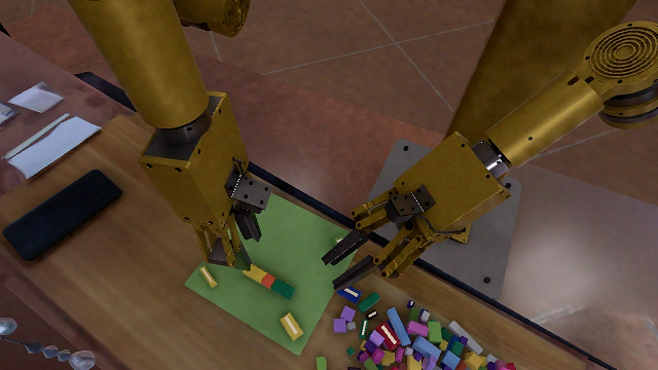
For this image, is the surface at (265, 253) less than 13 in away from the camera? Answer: No
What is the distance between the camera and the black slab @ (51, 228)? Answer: 21.3 in
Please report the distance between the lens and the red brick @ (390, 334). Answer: 18.0 in
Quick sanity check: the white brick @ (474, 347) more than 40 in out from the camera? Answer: No
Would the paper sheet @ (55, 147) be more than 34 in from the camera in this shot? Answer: No
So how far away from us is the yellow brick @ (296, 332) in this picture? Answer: 18.2 in
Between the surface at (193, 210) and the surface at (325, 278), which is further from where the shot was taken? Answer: The surface at (325, 278)
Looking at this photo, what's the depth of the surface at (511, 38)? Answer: 22.6 in
